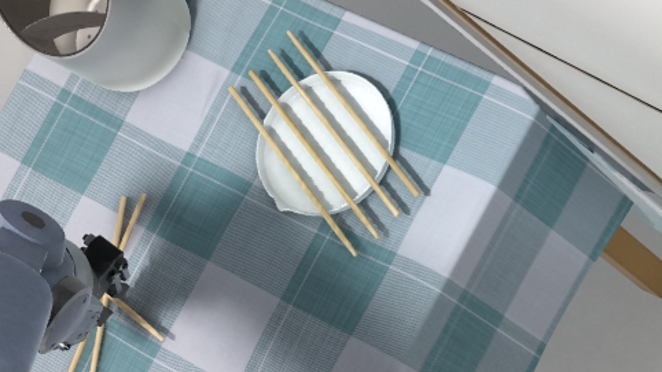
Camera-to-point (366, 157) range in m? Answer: 1.98
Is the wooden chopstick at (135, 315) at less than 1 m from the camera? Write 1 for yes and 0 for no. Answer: 0
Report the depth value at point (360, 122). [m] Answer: 1.98
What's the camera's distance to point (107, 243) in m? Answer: 1.92
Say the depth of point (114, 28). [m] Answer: 2.01
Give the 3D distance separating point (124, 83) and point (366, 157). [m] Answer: 0.24
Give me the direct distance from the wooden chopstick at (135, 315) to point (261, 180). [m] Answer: 0.15
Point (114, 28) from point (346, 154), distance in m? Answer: 0.22
